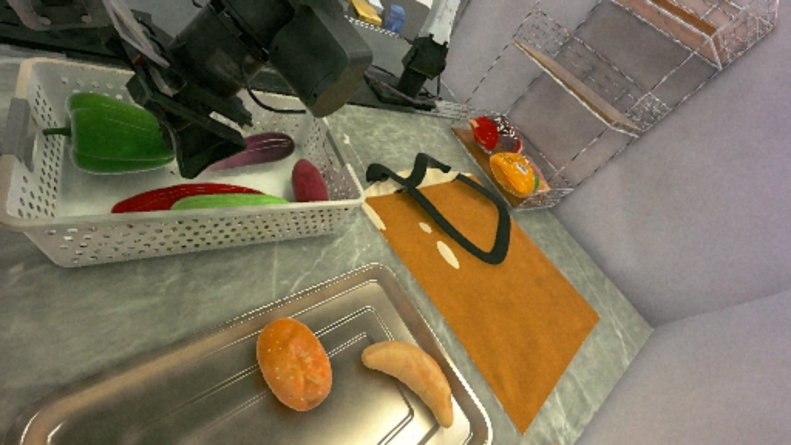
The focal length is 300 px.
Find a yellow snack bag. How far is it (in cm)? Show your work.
Location: (513, 167)
Edge pixels: (506, 153), (529, 196)
Apparent size = √((529 − 506)² + (196 − 153)²) = 49 px
Real size ≈ 11.2 cm
Distance from the camera = focal length × real size / apparent size = 300 × 11.2 / 49 = 68.6 cm
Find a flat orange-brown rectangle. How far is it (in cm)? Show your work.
Location: (529, 332)
Edge pixels: (414, 167), (561, 376)
Apparent size = √((561 − 414)² + (376 − 167)²) = 256 px
Real size ≈ 43.1 cm
Distance from the camera = focal length × real size / apparent size = 300 × 43.1 / 256 = 50.5 cm
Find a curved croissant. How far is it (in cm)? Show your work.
Location: (403, 359)
Edge pixels: (376, 343), (452, 404)
Apparent size = √((452 − 376)² + (404 − 343)²) = 97 px
Real size ≈ 10.3 cm
Distance from the camera = focal length × real size / apparent size = 300 × 10.3 / 97 = 31.9 cm
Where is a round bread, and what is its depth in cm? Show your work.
Location: (311, 377)
Edge pixels: (273, 321), (315, 406)
Apparent size = √((315 − 273)² + (406 − 321)²) = 95 px
Real size ≈ 8.5 cm
Distance from the camera = focal length × real size / apparent size = 300 × 8.5 / 95 = 26.8 cm
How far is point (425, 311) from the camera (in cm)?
41.2
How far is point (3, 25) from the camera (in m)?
0.369
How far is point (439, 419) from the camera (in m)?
0.310
